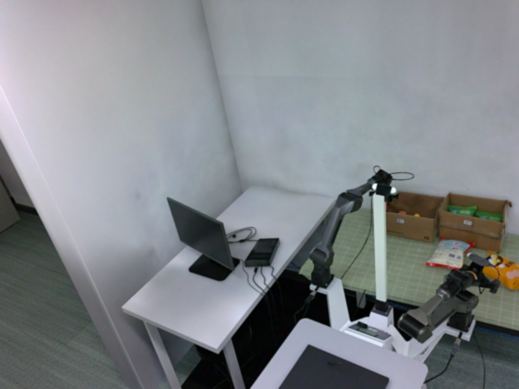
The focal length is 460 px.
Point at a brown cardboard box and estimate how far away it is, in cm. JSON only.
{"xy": [481, 227], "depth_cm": 211.9}
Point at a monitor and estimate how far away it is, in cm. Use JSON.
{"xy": [196, 226], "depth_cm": 220.3}
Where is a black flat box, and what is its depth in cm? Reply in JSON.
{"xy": [264, 257], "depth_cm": 230.8}
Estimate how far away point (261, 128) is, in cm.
272.9
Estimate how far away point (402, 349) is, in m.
1.82
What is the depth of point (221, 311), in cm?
208.7
